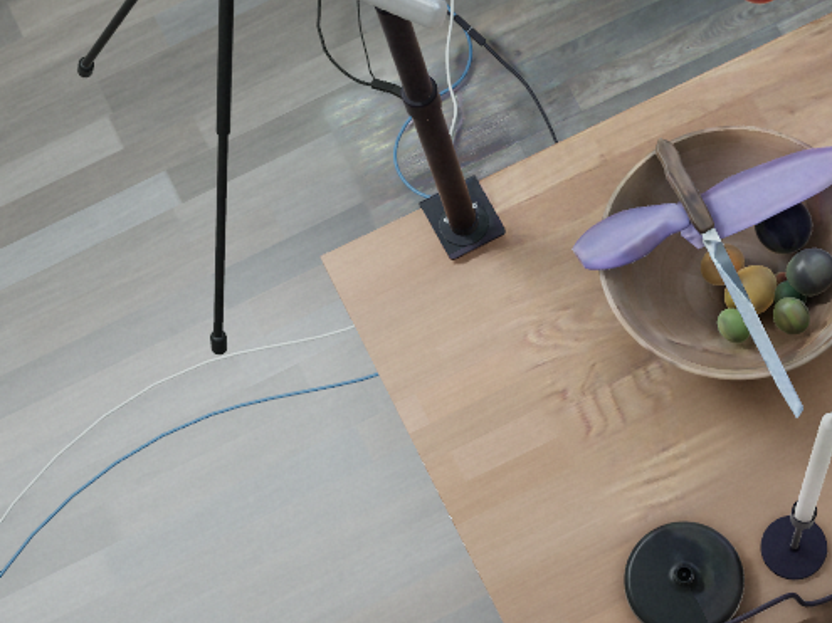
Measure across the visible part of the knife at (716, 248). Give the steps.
Physical size ≈ 36.9 cm
Opposite edges: (658, 139), (803, 411)
Size in pixels = √((803 − 658)² + (411 − 139)²) = 308 px
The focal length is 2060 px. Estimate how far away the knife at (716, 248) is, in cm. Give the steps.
Distance = focal length × physical size ÷ size in pixels = 2060 × 36.9 ÷ 308 = 246.8 cm
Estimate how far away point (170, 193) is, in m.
3.608
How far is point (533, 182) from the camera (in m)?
2.570
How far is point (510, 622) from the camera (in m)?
2.409
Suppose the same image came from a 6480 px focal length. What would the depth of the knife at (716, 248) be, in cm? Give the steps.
Distance = focal length × physical size ÷ size in pixels = 6480 × 36.9 ÷ 308 = 776.3 cm
